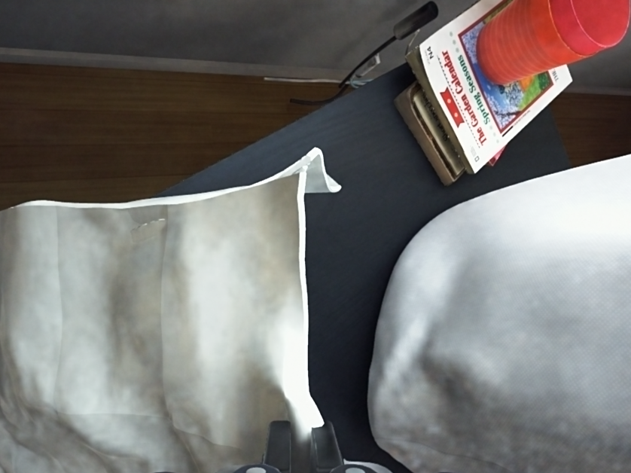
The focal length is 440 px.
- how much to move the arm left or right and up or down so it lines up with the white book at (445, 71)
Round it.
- 14 cm to the right and 25 cm up.
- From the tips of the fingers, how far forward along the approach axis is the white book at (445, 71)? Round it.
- Roughly 28 cm.
